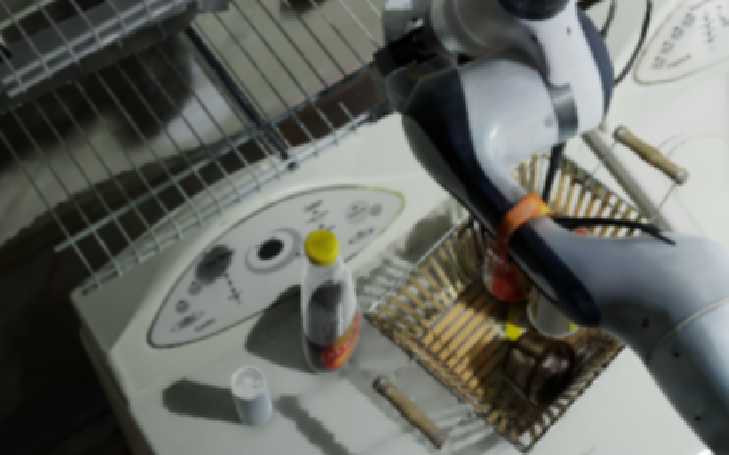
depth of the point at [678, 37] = 2.06 m
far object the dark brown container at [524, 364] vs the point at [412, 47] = the dark brown container at [524, 364]
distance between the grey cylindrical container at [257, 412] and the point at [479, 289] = 0.32 m
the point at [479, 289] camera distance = 1.99 m
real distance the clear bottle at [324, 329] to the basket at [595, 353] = 0.34 m
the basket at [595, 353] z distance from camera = 1.95 m
